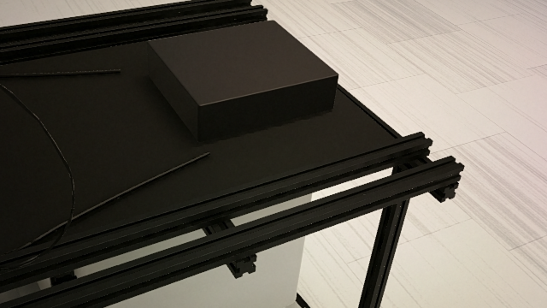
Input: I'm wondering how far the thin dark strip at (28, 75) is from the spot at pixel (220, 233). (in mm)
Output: Estimated: 529 mm.
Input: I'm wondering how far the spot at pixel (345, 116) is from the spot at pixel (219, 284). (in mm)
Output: Estimated: 379 mm.
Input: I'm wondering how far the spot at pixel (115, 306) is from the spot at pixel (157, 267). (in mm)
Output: Estimated: 311 mm.
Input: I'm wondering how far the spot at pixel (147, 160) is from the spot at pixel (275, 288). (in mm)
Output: Estimated: 449 mm.
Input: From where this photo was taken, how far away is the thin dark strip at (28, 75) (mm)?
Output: The camera is 1097 mm from the thin dark strip at (28, 75).
